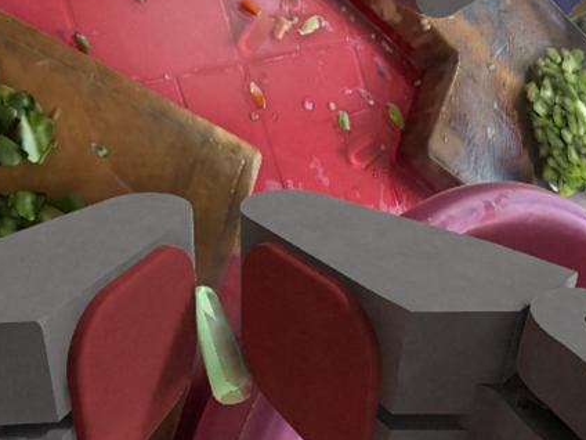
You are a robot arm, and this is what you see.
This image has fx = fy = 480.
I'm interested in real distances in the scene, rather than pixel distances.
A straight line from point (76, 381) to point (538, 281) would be 6.1 centimeters long.
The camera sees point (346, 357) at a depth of 6.8 centimeters.
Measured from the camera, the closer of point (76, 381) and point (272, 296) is point (76, 381).
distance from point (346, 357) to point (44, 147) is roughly 16.3 centimeters
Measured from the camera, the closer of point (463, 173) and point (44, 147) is point (44, 147).
